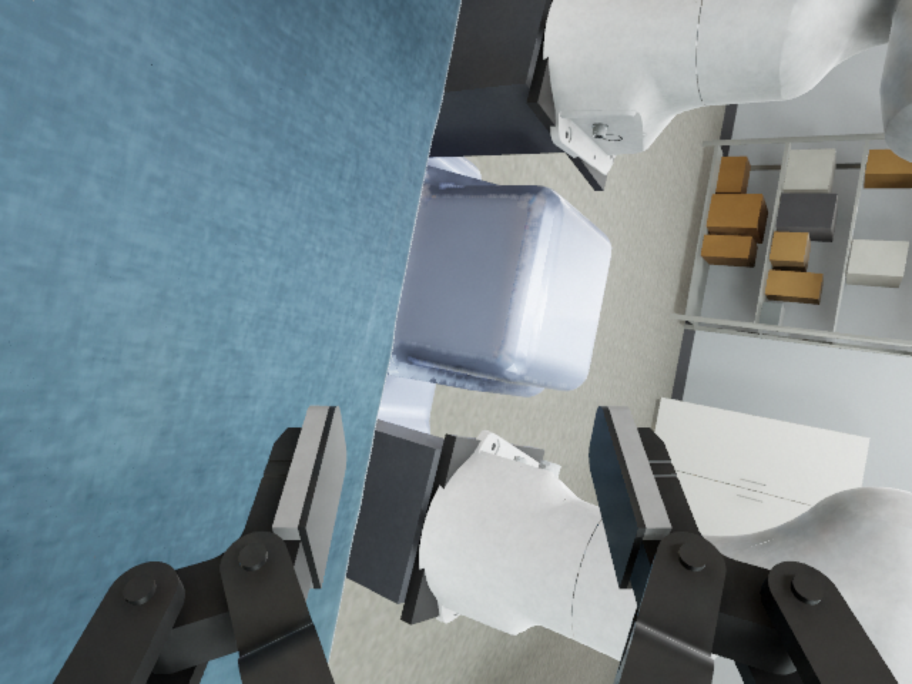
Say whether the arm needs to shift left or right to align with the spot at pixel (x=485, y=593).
Right
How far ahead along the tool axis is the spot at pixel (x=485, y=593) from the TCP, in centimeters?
16.7 centimeters
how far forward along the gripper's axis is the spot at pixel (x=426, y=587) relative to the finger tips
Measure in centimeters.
18.4 centimeters
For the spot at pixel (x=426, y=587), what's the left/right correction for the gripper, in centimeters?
Left 3.0 centimeters
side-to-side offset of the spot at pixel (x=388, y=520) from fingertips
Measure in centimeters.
Left 6.6 centimeters
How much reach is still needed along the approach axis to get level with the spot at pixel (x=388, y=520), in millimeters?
228 millimeters
